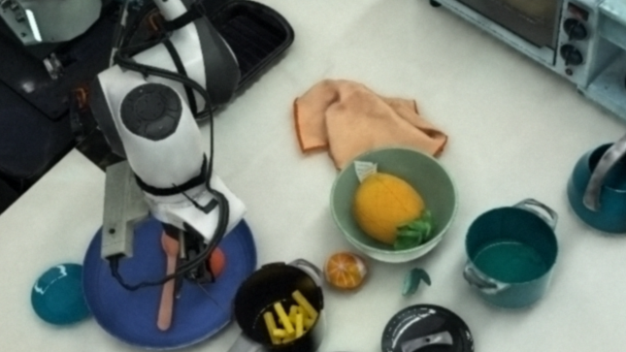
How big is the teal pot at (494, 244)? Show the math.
Actual size ~ 13.2 cm
Edges: (507, 308), (513, 205)
Size in the image = sqrt((513 - 507)**2 + (308 - 205)**2) = 103 px
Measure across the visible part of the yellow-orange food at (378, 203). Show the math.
Actual size ~ 8.4 cm
Edges: (362, 228), (397, 177)
Size in the image = sqrt((397 - 362)**2 + (228 - 177)**2) = 62 px
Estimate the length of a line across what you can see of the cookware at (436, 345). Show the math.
Actual size ~ 11.3 cm
Edges: (381, 345), (473, 345)
Size in the image = 473 - 381 = 92 px
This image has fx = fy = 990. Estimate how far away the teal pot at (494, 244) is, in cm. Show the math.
Distance from the camera = focal length * actual size / size in the image = 990 * 13.2 / 103 = 126.9 cm
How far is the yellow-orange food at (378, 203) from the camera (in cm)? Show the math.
Distance from the camera = focal length * actual size / size in the image = 990 * 8.4 / 62 = 134.1 cm
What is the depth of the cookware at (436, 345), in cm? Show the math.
Distance from the camera = focal length * actual size / size in the image = 990 * 11.3 / 92 = 121.6 cm
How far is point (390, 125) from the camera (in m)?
1.452
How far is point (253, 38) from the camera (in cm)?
165.5
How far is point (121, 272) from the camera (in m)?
1.424
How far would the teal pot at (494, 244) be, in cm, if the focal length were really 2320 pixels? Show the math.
Distance from the camera = focal length * actual size / size in the image = 2320 * 13.2 / 103 = 297.3 cm
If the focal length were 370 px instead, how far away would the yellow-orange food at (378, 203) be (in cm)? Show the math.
Distance from the camera = focal length * actual size / size in the image = 370 * 8.4 / 62 = 50.1 cm
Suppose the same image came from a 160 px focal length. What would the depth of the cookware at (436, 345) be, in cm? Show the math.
Distance from the camera = focal length * actual size / size in the image = 160 * 11.3 / 92 = 19.7 cm
